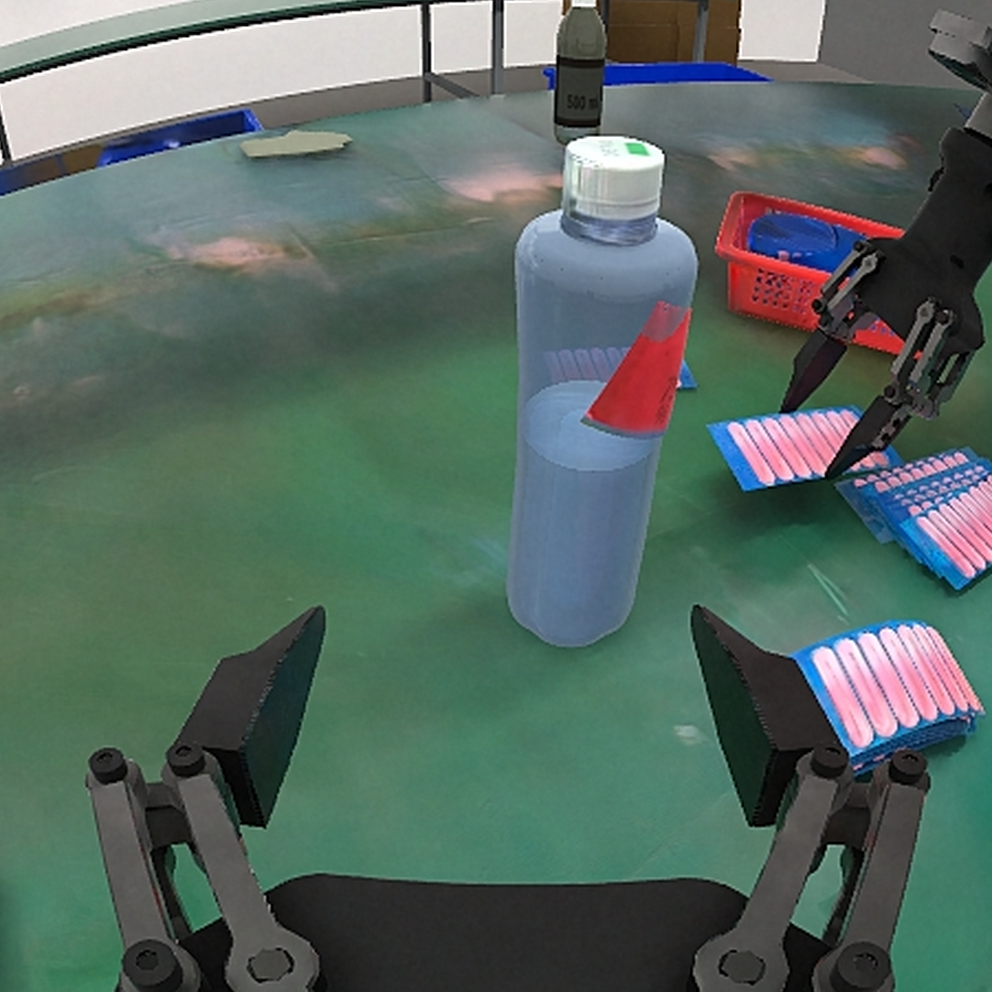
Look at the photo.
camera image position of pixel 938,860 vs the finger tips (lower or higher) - lower
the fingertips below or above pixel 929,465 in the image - below
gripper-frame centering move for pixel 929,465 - right 0.286 m / down 0.067 m
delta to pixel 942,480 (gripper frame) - right 0.287 m / down 0.072 m / forward 0.244 m
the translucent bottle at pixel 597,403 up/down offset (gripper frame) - up 0.026 m
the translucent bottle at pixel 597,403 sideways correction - right 0.030 m
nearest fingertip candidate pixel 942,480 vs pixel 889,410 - pixel 889,410
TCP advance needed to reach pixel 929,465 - 0.262 m
